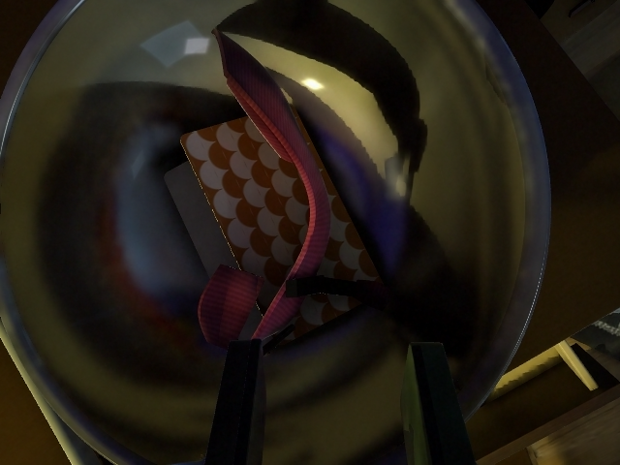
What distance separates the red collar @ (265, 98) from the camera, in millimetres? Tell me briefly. Close to 181 mm.
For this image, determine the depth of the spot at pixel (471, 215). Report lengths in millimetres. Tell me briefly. About 185 mm from the camera.
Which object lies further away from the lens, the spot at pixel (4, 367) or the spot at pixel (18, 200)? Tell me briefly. Looks like the spot at pixel (4, 367).
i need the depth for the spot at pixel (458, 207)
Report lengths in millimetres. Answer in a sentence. I'd say 192 mm.
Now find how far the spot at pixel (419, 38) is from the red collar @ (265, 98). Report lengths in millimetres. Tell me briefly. Around 57 mm.
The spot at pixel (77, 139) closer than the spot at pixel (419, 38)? nope
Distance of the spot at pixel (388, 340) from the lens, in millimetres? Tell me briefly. Maybe 204 mm.
